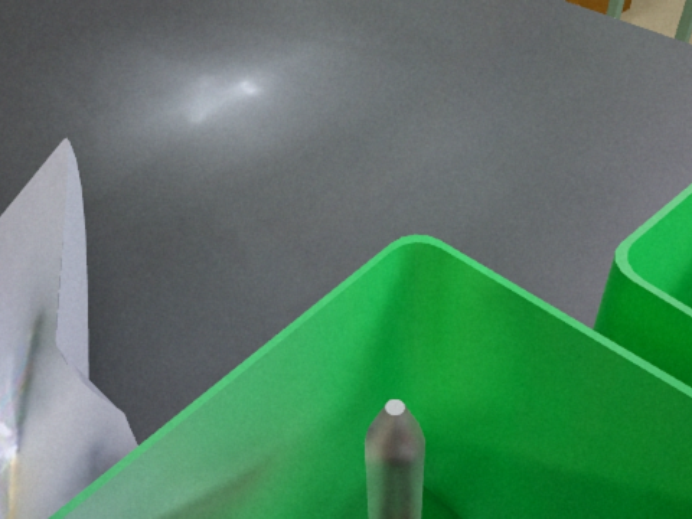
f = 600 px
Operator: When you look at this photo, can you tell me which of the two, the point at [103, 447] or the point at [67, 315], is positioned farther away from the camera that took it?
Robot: the point at [67, 315]
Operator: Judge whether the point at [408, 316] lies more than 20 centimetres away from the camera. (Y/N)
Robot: Y
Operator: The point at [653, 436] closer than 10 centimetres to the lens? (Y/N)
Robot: N
